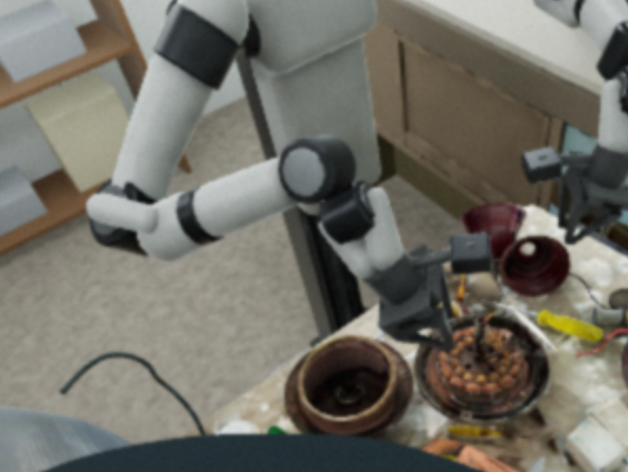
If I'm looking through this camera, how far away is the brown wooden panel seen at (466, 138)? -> 60.2in
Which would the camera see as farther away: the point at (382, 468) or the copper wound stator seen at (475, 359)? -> the copper wound stator seen at (475, 359)
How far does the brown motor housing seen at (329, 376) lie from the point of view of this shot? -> 37.7in
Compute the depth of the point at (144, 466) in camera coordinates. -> 13.5in
